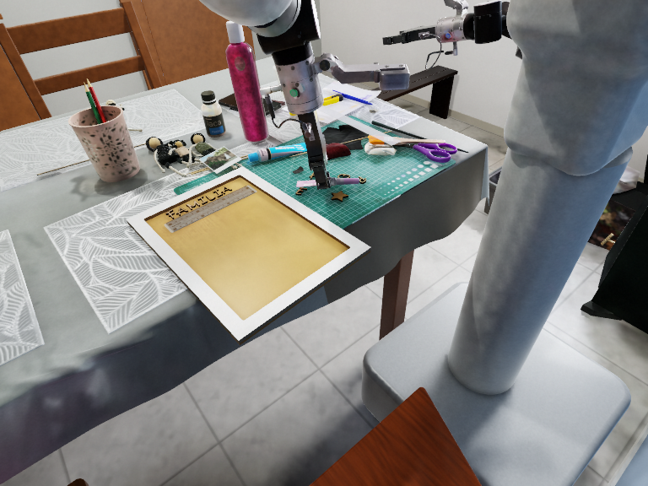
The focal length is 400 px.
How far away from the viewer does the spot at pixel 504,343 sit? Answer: 0.855 m
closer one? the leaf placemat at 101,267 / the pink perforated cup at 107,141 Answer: the leaf placemat
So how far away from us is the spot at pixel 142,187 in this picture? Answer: 0.769 m
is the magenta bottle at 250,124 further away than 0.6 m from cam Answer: yep
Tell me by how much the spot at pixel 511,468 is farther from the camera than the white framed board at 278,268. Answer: 0.284 m
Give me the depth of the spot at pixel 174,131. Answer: 0.949 m
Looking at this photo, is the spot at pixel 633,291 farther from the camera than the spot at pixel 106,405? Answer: yep
